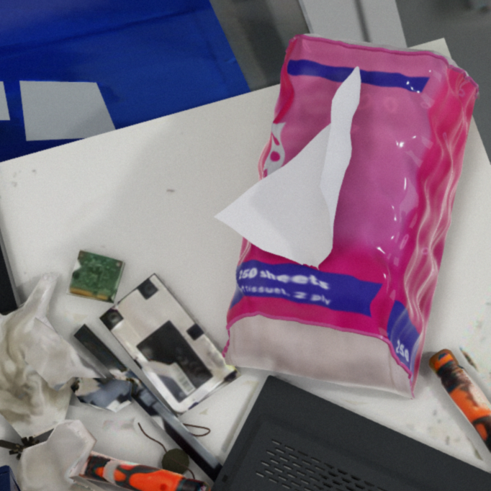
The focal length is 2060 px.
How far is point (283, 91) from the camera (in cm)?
112.0
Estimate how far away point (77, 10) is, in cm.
115.4
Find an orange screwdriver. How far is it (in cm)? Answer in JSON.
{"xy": [188, 490], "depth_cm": 112.3}
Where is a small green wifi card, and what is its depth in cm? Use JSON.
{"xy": [90, 273], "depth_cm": 118.5}
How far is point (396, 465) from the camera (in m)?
1.116
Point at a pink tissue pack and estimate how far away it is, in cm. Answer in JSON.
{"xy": [359, 310], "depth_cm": 107.1}
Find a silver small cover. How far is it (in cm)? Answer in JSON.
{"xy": [175, 373], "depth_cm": 115.9}
